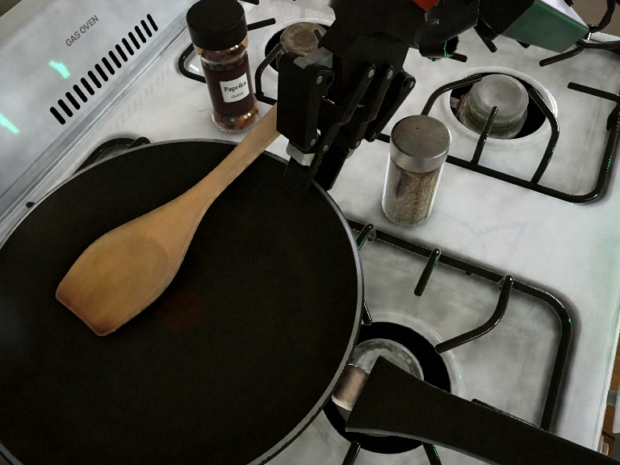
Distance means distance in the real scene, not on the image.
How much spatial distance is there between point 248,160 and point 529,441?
10.46 inches

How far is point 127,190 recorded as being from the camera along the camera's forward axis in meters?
0.42

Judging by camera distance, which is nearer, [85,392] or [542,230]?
[85,392]

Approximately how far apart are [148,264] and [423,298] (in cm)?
22.8

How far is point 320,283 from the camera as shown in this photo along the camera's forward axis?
37.8 cm

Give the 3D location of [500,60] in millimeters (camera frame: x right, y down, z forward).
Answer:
(221, -200, 604)

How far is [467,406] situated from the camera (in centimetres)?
27.5

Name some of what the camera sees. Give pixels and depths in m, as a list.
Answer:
- spice bottle (410, 196): 0.418 m
- wooden spatula (117, 281): 0.389 m
- paprika bottle (220, 75): 0.464 m
- stove grate (613, 117): 0.512 m

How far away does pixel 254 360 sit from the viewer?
0.36m

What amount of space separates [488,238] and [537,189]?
76 mm

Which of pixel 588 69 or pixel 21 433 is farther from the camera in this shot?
pixel 588 69

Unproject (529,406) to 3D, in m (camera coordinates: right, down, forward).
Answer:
(0.163, 0.129, 0.384)

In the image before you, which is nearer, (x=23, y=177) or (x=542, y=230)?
(x=542, y=230)

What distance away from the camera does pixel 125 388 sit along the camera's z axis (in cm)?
35.7

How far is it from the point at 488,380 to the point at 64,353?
1.043 ft

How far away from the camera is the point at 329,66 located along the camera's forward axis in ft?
1.04

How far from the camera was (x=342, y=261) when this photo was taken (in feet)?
1.20

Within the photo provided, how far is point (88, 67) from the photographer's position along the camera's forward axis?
0.52 m
